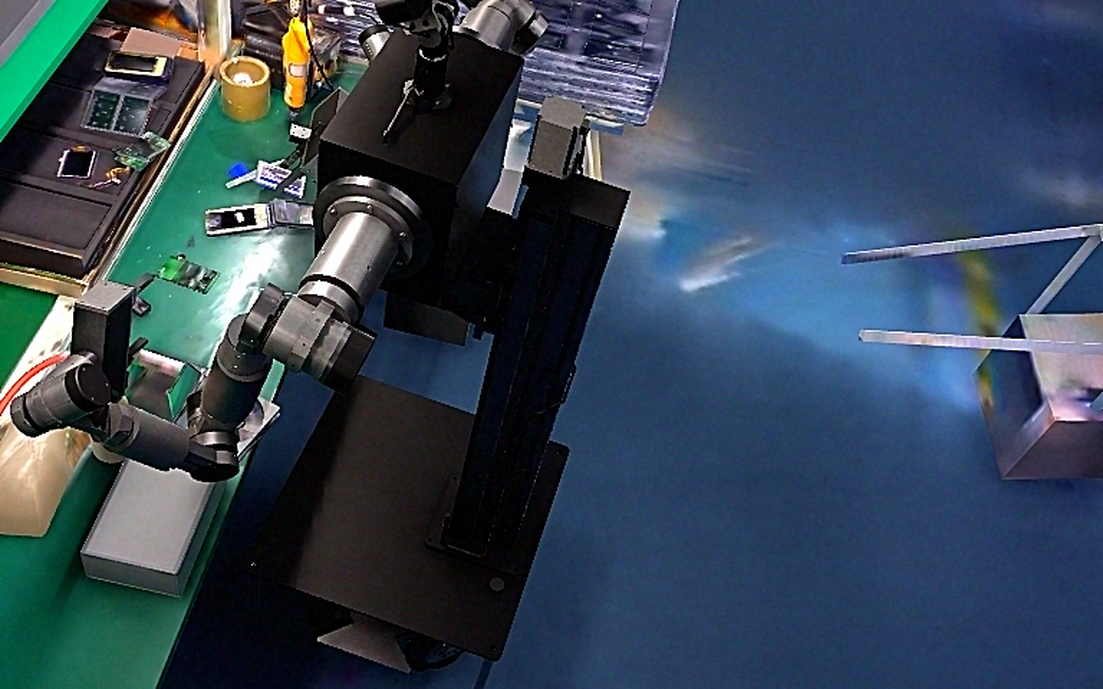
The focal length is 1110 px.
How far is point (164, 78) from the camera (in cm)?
207.9
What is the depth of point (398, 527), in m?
2.126
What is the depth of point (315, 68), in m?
2.175
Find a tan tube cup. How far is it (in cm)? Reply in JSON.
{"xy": [243, 101], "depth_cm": 211.9}
